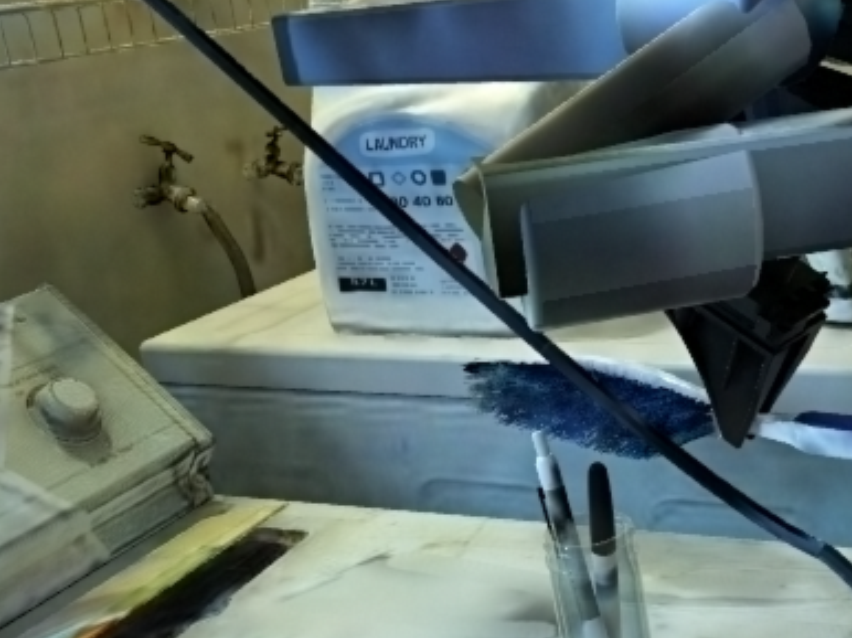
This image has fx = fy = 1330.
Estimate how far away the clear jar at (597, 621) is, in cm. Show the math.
Actual size ≈ 4.4 cm
Edge pixels: (558, 627), (648, 614)
Size in the image = √((648 − 558)² + (627 − 614)²) = 91 px
Distance from the camera = focal length × actual size ÷ size in the image = 1330 × 4.4 ÷ 91 = 64.3 cm
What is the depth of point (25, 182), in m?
1.335
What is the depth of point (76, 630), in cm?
76.7
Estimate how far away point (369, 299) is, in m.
1.064
